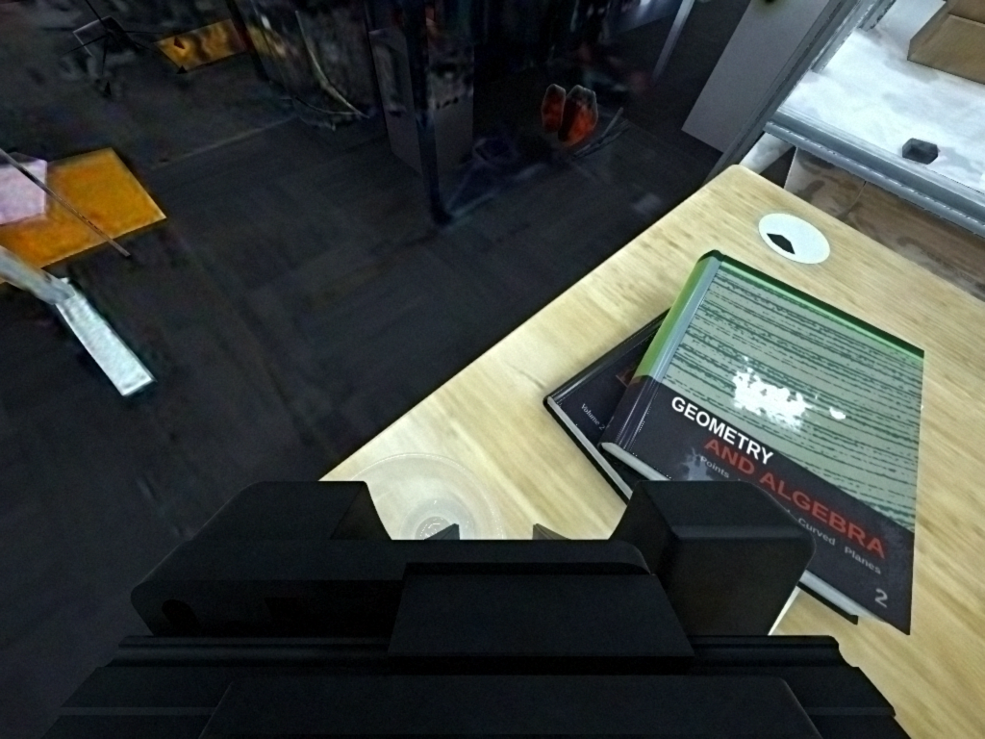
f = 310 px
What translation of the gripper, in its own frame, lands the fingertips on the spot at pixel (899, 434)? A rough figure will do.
Right by 31 cm, then down by 1 cm, then forward by 9 cm
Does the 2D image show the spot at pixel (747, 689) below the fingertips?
Yes
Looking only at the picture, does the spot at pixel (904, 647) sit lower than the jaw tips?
Yes
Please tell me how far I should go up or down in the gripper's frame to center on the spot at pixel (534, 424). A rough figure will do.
Down by 3 cm
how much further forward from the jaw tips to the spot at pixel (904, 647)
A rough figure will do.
Roughly 3 cm
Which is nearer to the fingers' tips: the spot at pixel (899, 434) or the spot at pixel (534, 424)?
The spot at pixel (534, 424)
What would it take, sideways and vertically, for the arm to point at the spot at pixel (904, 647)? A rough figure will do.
Right by 31 cm, then down by 15 cm
